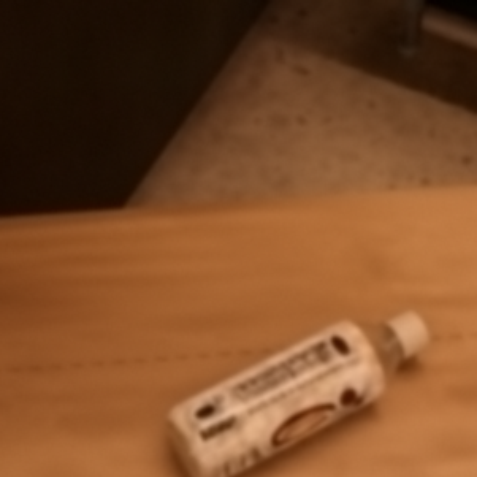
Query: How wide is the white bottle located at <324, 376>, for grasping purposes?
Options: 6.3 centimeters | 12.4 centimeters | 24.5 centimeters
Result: 6.3 centimeters
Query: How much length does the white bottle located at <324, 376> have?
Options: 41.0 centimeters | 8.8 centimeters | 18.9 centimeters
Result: 18.9 centimeters
